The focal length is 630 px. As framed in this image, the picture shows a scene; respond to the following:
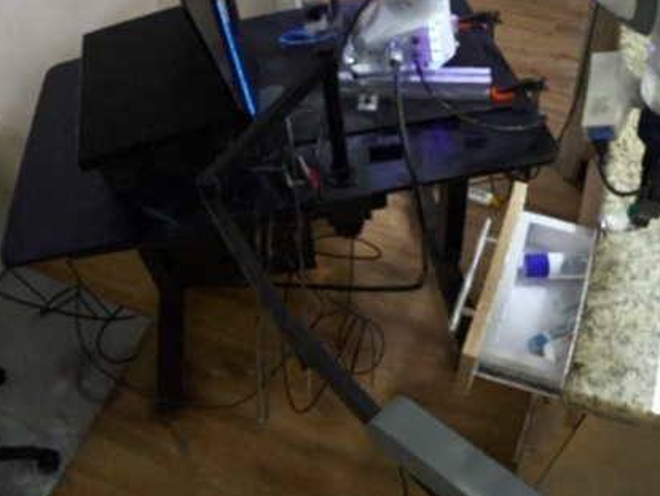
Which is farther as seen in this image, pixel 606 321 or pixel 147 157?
pixel 147 157

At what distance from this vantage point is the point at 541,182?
194.7 centimetres

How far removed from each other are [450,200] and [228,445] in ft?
2.69

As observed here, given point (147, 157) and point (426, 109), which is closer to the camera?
point (147, 157)

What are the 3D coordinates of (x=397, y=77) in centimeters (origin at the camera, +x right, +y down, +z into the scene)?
(11.9, -29.4, 105.9)

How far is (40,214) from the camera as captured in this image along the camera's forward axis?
107.2 centimetres

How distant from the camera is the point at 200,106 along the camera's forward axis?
3.181 feet

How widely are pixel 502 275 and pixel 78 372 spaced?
1297 millimetres

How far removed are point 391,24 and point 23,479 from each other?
56.62 inches

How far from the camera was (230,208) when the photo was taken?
1.03m

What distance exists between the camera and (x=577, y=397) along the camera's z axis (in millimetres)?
655

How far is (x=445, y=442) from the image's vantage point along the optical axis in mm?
406

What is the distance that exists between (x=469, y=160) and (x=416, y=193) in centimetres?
11.3

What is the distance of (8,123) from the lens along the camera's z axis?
160.2cm

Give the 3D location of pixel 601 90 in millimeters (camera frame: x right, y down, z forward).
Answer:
(282, -161, 596)

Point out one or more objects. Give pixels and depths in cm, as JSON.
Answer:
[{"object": "open drawer", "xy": [495, 351], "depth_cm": 77.6}]

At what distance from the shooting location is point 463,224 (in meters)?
1.59
